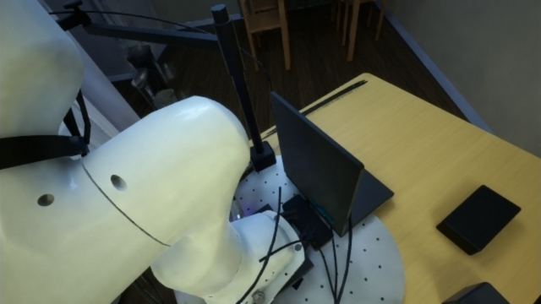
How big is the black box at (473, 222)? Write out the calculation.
Real span ≈ 14.7 cm
Edge pixels: (454, 243), (501, 195)
Span in pixels = sqrt((501 - 454)^2 + (243 - 195)^2) = 67 px
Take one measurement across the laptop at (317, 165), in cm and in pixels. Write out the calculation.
Real span ≈ 30.3 cm
Edge pixels: (274, 122), (368, 216)
Span in pixels = sqrt((368 - 274)^2 + (216 - 122)^2) = 133 px
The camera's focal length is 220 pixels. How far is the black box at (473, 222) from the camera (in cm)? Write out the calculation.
Depth = focal length * real span / span in pixels = 220 * 14.7 / 67 = 48.3 cm
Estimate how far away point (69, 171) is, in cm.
16.3
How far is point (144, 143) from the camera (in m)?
0.175
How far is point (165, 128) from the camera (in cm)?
18.2
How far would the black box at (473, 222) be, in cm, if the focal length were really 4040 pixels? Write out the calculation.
Depth = focal length * real span / span in pixels = 4040 * 14.7 / 67 = 886.4 cm
